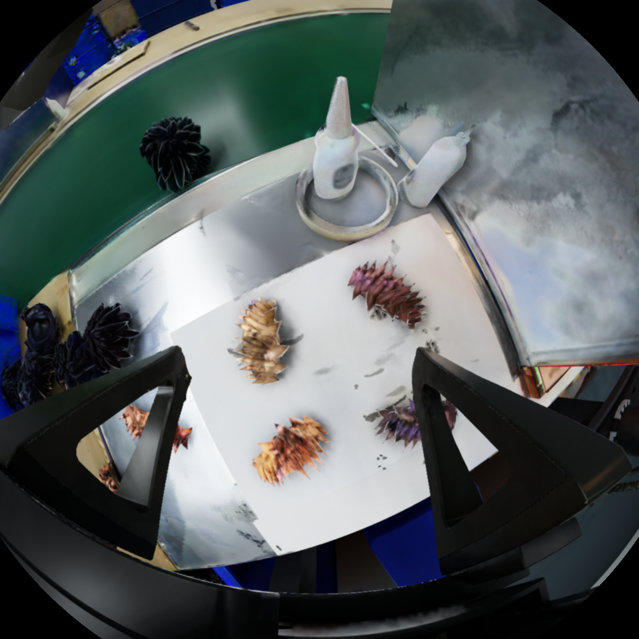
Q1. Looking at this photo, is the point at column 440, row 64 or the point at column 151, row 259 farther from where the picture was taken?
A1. The point at column 151, row 259.

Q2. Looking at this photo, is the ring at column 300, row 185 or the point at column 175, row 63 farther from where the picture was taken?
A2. The point at column 175, row 63.

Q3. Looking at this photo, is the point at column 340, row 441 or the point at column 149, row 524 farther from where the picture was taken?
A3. The point at column 340, row 441.

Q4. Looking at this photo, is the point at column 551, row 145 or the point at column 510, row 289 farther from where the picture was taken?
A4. The point at column 510, row 289.

